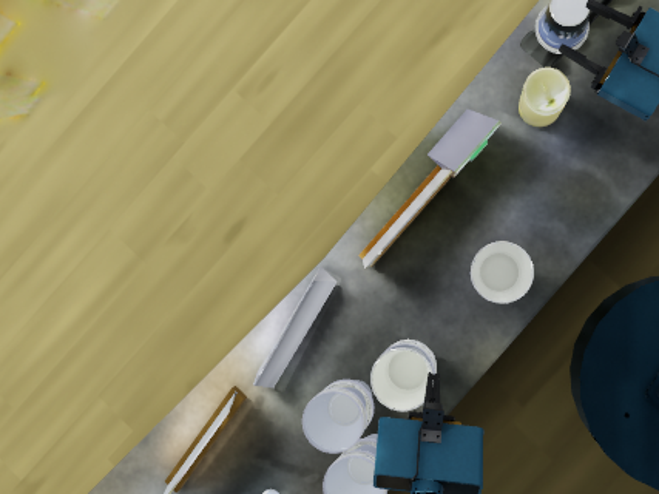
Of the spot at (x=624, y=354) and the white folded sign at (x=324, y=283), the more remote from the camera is the spot at (x=624, y=354).
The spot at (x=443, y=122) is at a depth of 1.61 m.
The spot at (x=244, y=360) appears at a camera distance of 1.65 m.
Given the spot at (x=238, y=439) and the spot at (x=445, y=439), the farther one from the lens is the spot at (x=238, y=439).
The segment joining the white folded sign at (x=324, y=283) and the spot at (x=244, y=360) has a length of 0.21 m.
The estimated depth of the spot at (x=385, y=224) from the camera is 1.62 m.
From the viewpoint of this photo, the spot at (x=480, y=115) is 1.53 m away.
